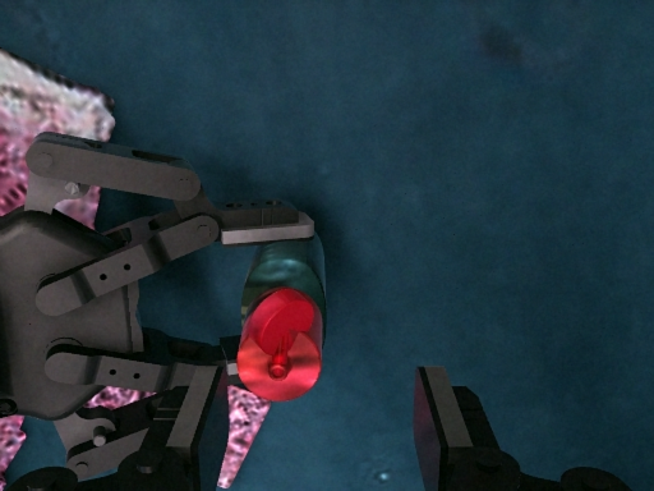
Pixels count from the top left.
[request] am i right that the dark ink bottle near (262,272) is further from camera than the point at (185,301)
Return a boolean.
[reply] False
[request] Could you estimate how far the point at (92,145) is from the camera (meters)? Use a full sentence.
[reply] The distance from the camera to the point at (92,145) is 0.254 meters.
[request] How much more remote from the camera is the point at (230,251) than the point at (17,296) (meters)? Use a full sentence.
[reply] The depth of the point at (230,251) minus the depth of the point at (17,296) comes out to 0.082 meters.
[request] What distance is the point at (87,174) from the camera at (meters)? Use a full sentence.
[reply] Measured from the camera, the point at (87,174) is 0.240 meters away.
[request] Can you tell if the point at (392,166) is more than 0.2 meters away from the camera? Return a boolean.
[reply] True
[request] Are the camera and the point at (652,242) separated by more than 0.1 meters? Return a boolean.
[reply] True
